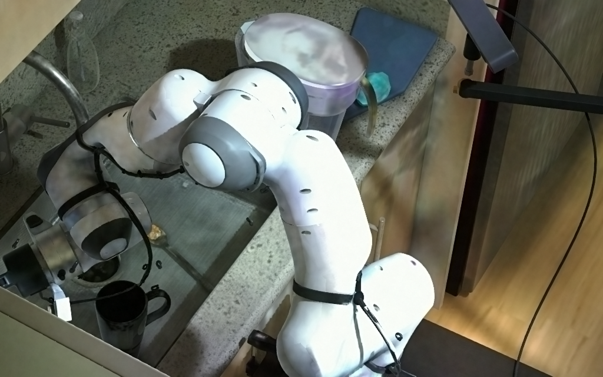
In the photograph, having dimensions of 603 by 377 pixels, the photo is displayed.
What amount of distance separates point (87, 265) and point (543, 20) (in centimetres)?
112.7

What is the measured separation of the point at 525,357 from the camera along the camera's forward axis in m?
3.682

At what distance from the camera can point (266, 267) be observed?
9.023ft

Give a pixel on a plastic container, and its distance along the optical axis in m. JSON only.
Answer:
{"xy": [328, 98], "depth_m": 2.701}

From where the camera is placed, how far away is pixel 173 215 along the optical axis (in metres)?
3.008

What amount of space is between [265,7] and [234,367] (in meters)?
0.765

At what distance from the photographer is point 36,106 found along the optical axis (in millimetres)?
2958

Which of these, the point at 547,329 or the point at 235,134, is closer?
the point at 235,134

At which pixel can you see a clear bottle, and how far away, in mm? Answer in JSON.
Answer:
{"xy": [89, 73], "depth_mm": 2941}

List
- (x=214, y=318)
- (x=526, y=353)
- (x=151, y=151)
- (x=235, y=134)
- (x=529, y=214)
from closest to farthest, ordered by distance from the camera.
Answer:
1. (x=235, y=134)
2. (x=151, y=151)
3. (x=214, y=318)
4. (x=526, y=353)
5. (x=529, y=214)

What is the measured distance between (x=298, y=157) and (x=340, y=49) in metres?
0.675

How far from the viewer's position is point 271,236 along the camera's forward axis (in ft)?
9.163

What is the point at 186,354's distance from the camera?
263.1 cm

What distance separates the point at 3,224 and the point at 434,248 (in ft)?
3.800

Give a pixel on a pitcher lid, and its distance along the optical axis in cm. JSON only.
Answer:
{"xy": [323, 54], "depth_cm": 270.8}

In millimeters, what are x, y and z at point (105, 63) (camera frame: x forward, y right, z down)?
(3034, -374, -237)

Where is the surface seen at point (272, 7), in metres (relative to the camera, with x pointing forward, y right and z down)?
(3.148, -0.058, -0.357)

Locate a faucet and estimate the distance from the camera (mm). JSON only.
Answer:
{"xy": [60, 80], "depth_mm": 2556}

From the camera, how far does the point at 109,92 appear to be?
2.989 m

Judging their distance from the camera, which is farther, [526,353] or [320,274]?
[526,353]

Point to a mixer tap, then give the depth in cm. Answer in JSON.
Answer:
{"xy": [29, 119], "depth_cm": 285.2}

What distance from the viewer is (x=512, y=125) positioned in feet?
10.792
